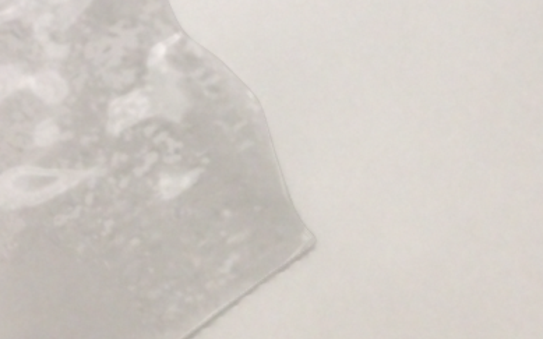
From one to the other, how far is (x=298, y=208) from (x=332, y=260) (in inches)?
0.98

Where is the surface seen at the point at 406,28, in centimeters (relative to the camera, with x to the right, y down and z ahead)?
(5.9, -6.1, 38.0)

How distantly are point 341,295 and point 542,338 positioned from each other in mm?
89

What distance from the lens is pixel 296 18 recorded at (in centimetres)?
37.0

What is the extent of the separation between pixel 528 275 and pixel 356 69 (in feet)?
0.372

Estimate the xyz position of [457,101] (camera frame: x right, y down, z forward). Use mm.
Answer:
(80, -30, 379)

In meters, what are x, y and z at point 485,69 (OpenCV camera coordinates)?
(0.094, -0.044, 0.385)

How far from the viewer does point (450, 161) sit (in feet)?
1.227

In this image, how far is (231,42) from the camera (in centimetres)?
36.2

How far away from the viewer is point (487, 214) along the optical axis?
374 mm

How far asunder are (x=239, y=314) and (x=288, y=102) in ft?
0.288

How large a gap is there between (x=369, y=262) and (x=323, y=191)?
0.113 feet

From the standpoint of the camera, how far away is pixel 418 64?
0.378 meters

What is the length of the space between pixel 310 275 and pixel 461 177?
7.8 centimetres

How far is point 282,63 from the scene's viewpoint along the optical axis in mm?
366

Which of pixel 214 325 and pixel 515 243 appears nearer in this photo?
pixel 214 325

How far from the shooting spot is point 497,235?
373 millimetres

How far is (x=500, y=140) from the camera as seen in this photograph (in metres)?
0.381

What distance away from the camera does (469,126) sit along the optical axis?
14.91 inches

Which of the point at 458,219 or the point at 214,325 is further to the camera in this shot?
the point at 458,219
